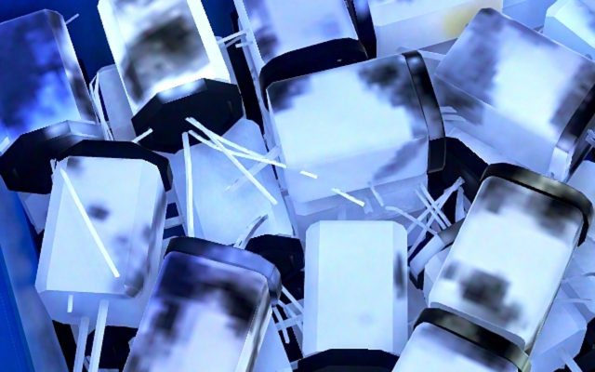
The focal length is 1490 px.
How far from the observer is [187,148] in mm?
400

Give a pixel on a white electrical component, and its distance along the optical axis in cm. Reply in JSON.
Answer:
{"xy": [532, 247], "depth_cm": 36.3}

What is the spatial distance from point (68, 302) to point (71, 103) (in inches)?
2.16

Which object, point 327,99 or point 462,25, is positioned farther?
point 462,25

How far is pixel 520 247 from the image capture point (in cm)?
36.3

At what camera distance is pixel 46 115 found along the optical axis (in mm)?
388

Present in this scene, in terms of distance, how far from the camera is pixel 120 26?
1.310 feet

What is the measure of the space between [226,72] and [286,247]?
49 mm

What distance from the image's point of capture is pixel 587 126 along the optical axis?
0.379m

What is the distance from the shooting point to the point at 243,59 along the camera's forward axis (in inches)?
16.50

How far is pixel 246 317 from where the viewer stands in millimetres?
359

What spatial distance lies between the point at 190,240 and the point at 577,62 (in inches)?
4.35

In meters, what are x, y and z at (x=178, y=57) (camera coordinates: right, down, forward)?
(-0.031, -0.034, 0.394)

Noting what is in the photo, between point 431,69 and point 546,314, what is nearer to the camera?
point 546,314

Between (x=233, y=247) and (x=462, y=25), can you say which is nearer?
(x=233, y=247)

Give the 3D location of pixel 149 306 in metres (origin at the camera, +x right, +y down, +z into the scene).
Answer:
(-0.036, 0.029, 0.362)

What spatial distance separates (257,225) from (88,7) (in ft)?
0.267

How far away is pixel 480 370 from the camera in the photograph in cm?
34.9
